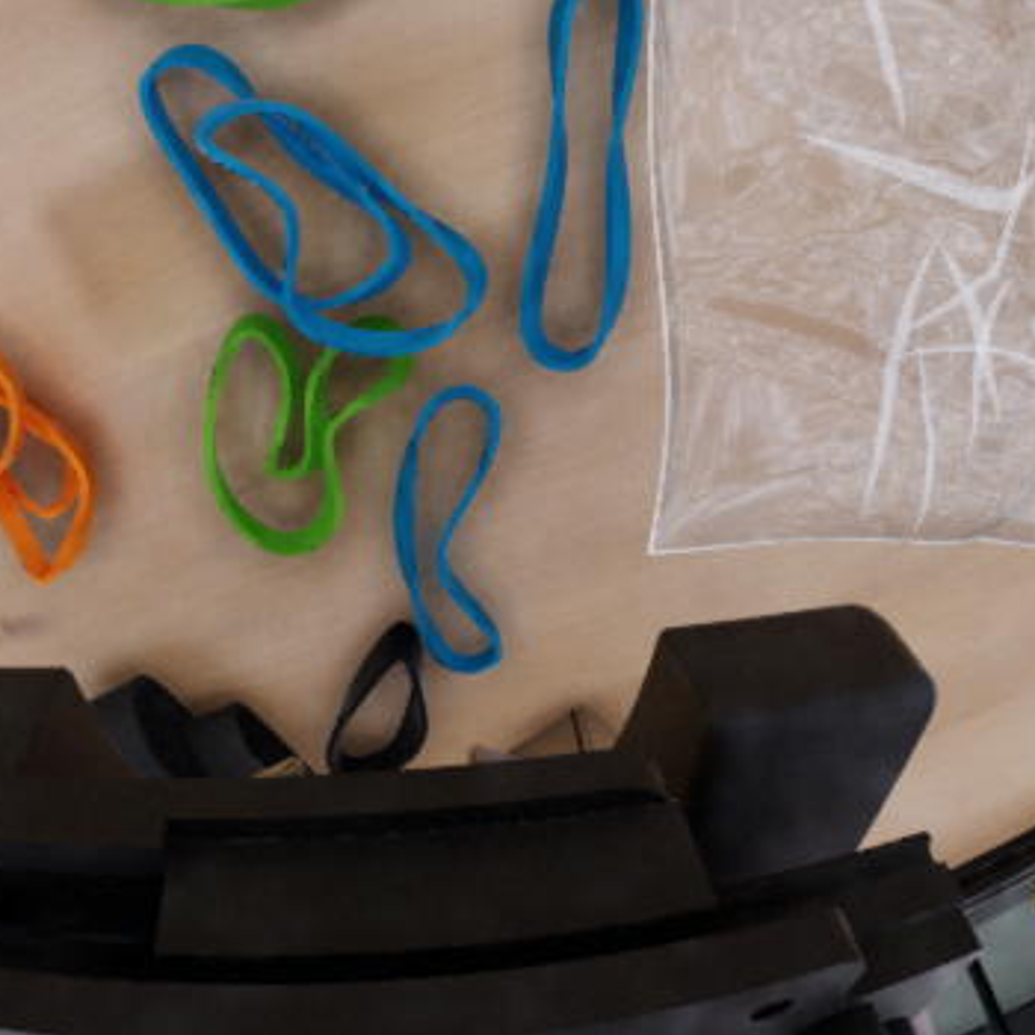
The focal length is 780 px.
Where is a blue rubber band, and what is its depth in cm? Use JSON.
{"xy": [554, 181], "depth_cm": 13.7}
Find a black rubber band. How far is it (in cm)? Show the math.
Location: (412, 740)
Edge pixels: (346, 689), (428, 718)
Size in pixels = √((428 − 346)² + (718 − 689)²) = 87 px
Real size ≈ 2.3 cm
Depth = focal length × real size ÷ size in pixels = 780 × 2.3 ÷ 87 = 20.6 cm
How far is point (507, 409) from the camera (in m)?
0.17
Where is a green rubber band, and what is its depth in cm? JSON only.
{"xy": [320, 442], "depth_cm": 16.3}
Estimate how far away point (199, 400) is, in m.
0.16
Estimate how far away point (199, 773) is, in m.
0.22
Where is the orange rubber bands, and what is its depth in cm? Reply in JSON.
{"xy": [28, 551], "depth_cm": 16.3}
